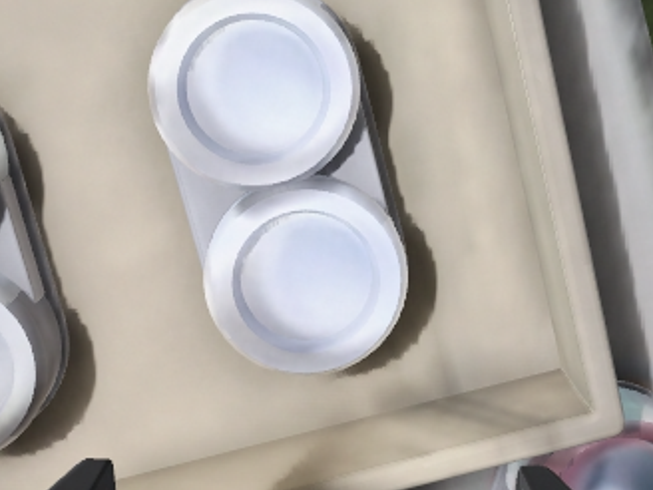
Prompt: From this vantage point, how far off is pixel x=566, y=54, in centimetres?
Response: 16.4 centimetres.

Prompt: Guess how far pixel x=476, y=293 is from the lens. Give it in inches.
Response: 6.6 inches.

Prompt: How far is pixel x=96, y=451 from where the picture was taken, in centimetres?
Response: 17.1 centimetres.

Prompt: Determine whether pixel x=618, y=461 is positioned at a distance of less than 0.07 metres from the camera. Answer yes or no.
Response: No.

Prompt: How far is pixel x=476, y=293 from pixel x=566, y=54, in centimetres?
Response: 3.9 centimetres.

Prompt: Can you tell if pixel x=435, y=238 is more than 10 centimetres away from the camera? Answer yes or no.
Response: Yes.

